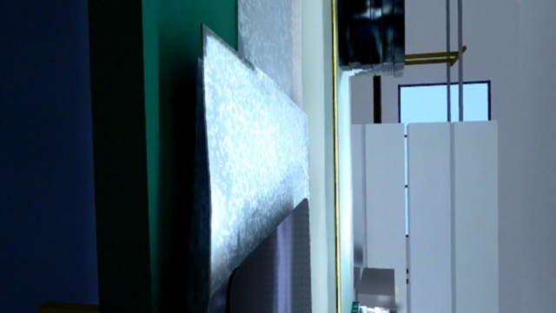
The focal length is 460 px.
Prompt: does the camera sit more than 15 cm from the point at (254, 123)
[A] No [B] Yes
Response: [B]

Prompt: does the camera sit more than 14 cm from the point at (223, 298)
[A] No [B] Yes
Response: [B]

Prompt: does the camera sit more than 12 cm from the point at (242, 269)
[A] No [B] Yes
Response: [B]

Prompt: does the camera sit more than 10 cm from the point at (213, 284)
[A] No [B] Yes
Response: [B]

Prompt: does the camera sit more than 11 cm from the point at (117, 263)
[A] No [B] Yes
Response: [B]

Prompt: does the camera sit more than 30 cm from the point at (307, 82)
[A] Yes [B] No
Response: [A]

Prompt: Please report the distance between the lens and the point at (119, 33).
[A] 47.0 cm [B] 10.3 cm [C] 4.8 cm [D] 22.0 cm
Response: [D]

